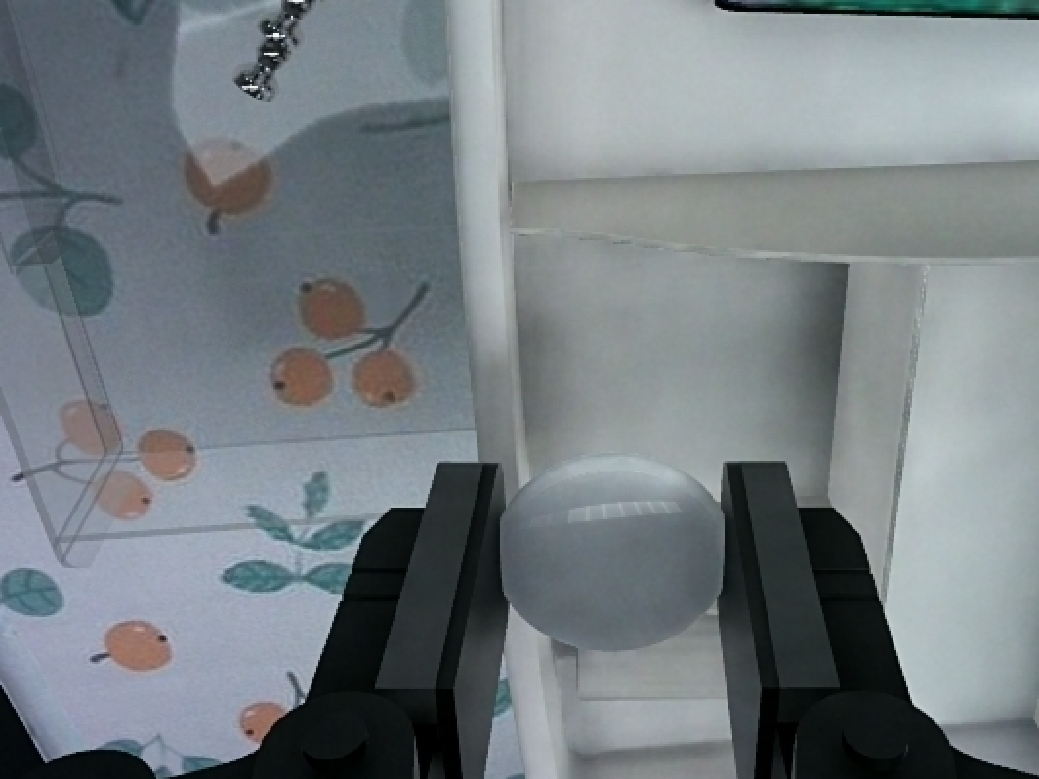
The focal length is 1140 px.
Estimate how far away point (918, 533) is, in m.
0.204
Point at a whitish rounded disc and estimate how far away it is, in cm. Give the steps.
Position in the image: (645, 532)
Edges: (499, 551), (724, 551)
Apparent size = 724 - 499 = 225 px
Real size ≈ 2.5 cm
Depth = focal length · real size / apparent size = 1140 · 2.5 / 225 = 12.7 cm
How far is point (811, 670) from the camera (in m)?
0.097
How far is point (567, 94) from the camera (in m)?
0.160
